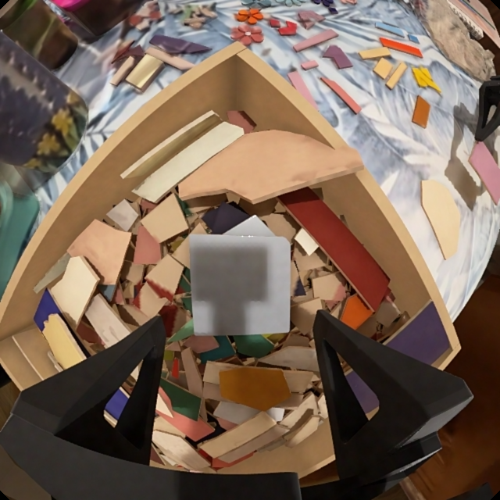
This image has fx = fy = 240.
### What left-right shift would put the TCP in line with the orange flower at column 242, row 17? I need it in cm. Answer in a sentence.
I'd say 0.5 cm right.

### What left-right shift would put the TCP in line with the orange tile at column 251, row 387? I need it in cm. Answer in a sentence.
I'd say 0.7 cm right.

### What left-right shift would put the TCP in line with the pink tile at column 482, row 162? I need it in cm. Answer in a sentence.
I'd say 25.9 cm right.

